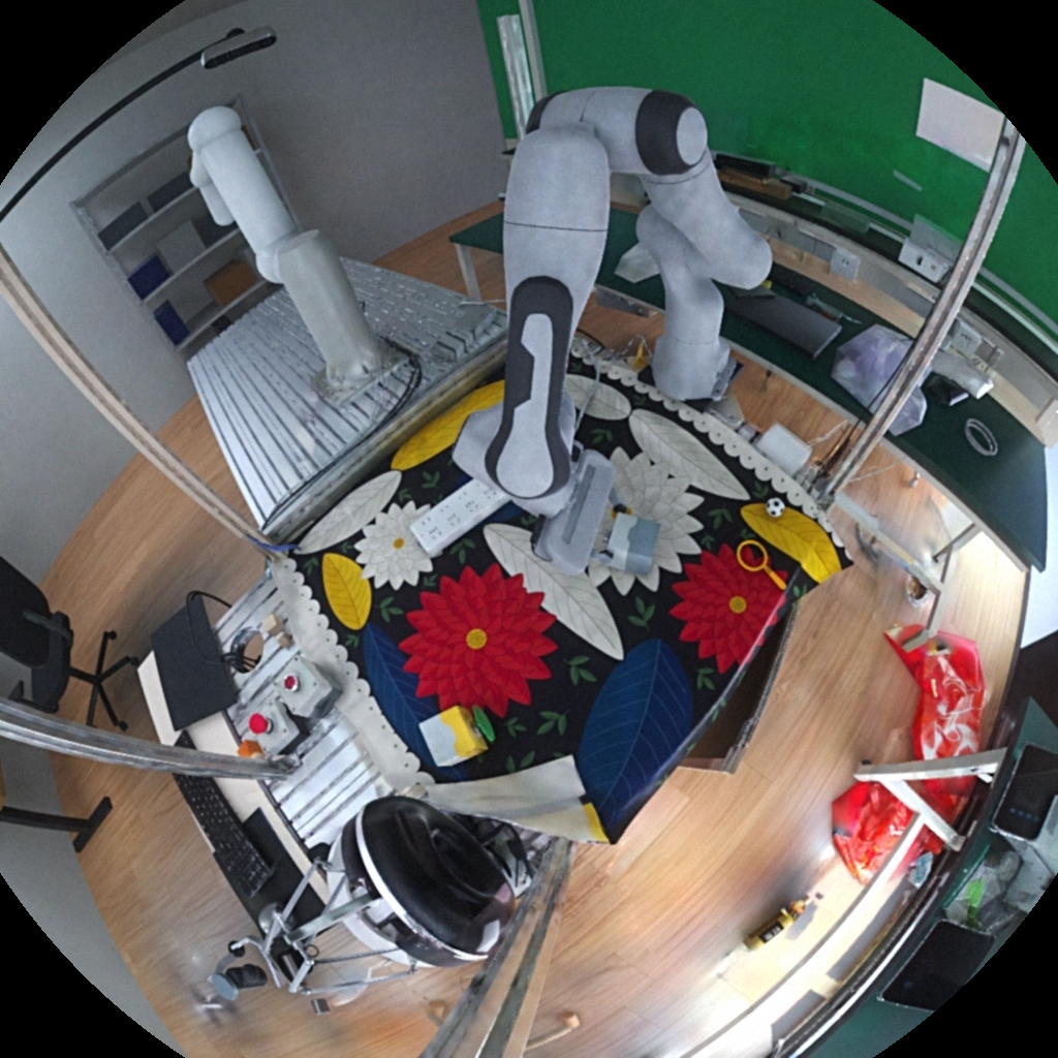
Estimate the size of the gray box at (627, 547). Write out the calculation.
Physical span: about 9.2 cm
Edges: (622, 569), (636, 516)
Span in the image = sqrt((636 - 622)^2 + (569 - 516)^2) = 55 px
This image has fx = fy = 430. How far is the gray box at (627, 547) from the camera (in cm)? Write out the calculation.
Distance from the camera = focal length * physical span / span in the image = 430 * 9.2 / 55 = 71.9 cm
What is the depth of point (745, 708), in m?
0.712
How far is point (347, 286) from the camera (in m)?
0.790
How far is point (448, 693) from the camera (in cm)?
65.8
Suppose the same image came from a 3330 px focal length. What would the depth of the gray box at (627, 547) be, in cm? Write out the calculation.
Distance from the camera = focal length * physical span / span in the image = 3330 * 9.2 / 55 = 557.0 cm
